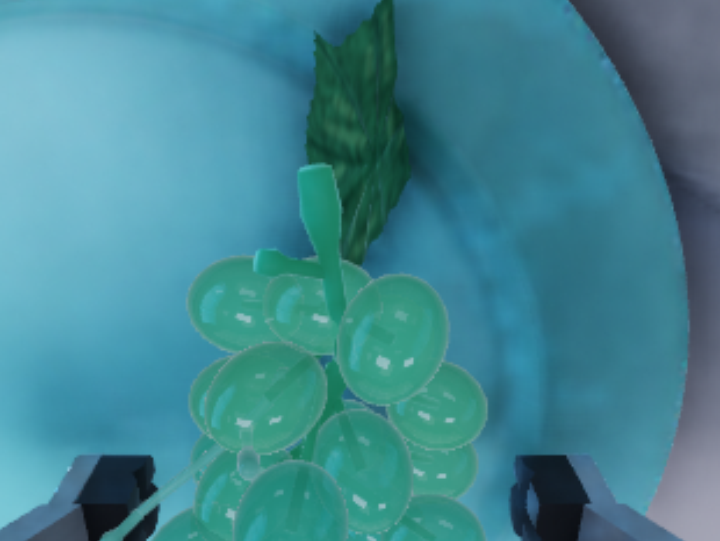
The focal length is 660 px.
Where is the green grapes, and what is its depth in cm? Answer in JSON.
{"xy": [284, 500], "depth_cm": 8.9}
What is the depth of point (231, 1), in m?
0.113
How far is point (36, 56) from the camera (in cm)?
12.3
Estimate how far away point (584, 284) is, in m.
0.133
